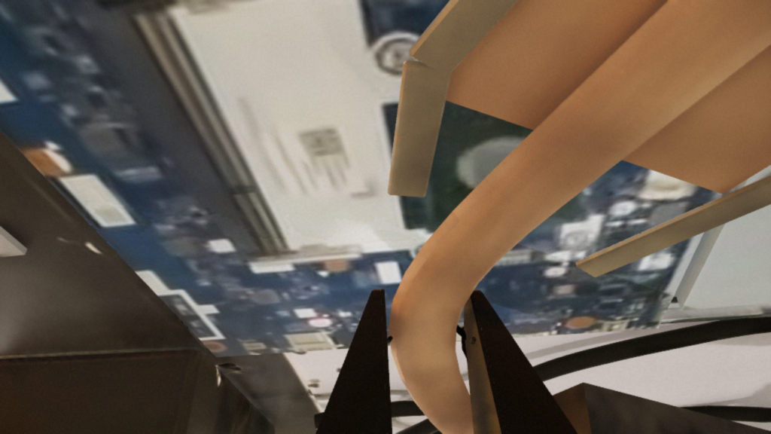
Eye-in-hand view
my fingertips and the black looped cable at (709, 328): how far apart in m? No need to be exact.
0.15
